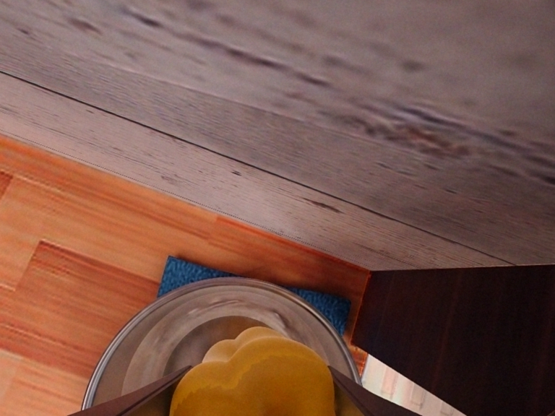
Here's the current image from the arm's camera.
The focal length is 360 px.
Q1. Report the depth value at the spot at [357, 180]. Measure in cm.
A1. ~8.4 cm

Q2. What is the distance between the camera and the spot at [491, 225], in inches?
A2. ~3.2 in

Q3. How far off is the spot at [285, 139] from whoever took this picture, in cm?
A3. ~7.5 cm

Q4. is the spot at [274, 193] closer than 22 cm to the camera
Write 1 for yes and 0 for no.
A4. 1

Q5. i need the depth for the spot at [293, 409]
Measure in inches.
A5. ~3.6 in

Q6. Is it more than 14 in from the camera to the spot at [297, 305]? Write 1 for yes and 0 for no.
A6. 0

